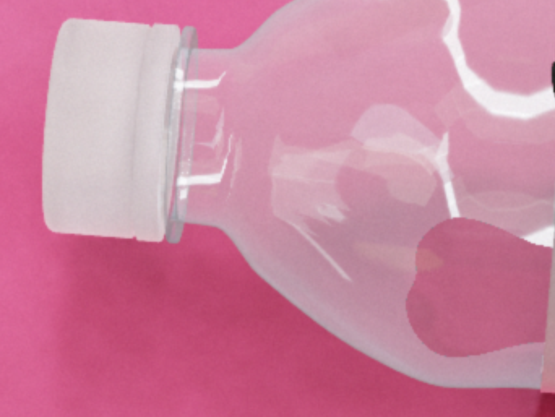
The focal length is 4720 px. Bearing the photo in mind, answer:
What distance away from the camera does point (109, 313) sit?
710mm

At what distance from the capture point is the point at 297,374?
703 millimetres

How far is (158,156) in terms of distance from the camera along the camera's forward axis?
26.72 inches

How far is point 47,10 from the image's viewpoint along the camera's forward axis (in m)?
0.750

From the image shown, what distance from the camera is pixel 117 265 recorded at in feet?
2.350

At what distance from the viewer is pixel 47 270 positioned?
2.348 feet

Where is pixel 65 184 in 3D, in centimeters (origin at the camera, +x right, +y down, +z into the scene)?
(-3.1, -0.4, 68.2)

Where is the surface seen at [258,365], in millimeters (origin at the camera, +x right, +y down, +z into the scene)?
(-3, 23, 704)

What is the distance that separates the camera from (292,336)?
0.708 m

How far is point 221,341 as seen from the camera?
70.7cm

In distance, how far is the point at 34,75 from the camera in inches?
29.17
